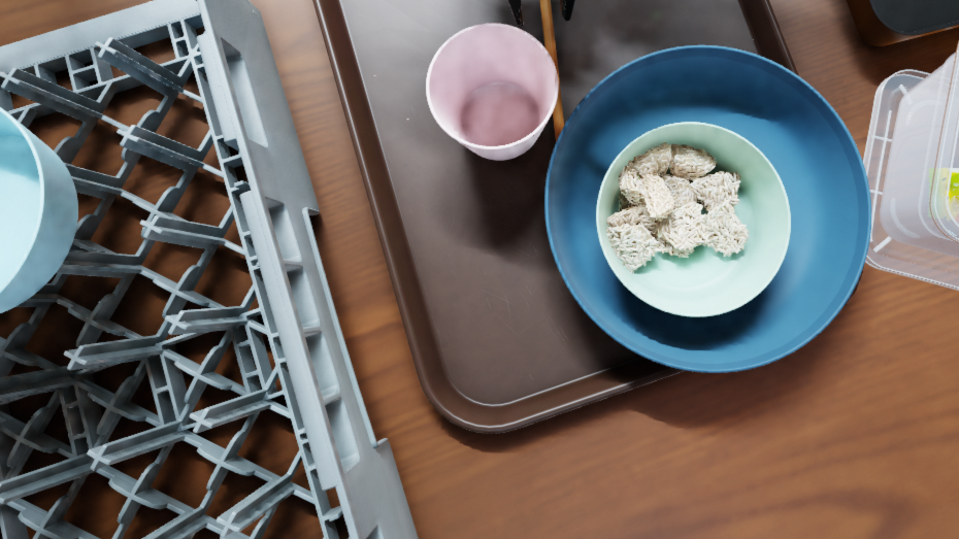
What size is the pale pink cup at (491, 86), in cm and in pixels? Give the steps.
Physical size ~ 8.0 cm
Edge pixels: (456, 140), (528, 33)
Size in the image = sqrt((528 - 456)**2 + (140 - 33)**2) = 129 px
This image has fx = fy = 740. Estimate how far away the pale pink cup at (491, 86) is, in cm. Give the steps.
Depth = focal length * physical size / size in the image = 740 * 8.0 / 129 = 45.9 cm
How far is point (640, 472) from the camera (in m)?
0.475
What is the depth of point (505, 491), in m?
0.470
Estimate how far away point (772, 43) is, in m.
0.517
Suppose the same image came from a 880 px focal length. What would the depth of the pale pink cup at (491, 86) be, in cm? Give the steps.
Depth = focal length * physical size / size in the image = 880 * 8.0 / 129 = 54.6 cm
